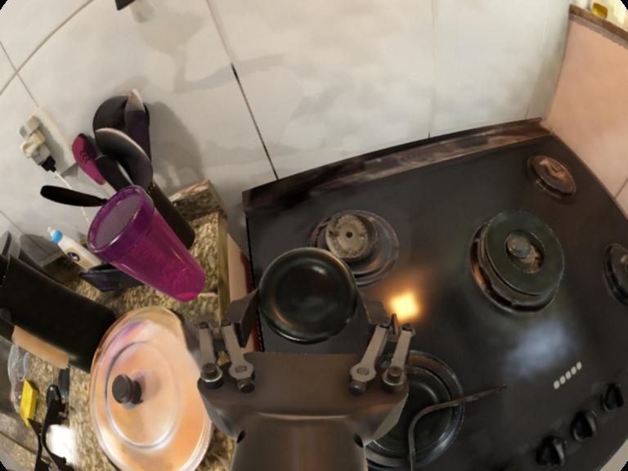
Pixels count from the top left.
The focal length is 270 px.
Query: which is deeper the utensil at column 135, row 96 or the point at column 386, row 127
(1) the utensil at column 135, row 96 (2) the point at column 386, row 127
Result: 2
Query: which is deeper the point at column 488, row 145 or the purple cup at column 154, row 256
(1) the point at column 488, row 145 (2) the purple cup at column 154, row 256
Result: 1
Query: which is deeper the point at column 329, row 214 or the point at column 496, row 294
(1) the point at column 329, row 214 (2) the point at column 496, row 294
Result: 1
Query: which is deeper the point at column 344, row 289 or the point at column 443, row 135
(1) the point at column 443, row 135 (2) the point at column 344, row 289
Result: 1
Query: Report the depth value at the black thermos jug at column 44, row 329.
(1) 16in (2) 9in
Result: 2
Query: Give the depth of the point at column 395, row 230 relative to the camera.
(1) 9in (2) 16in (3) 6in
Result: 2
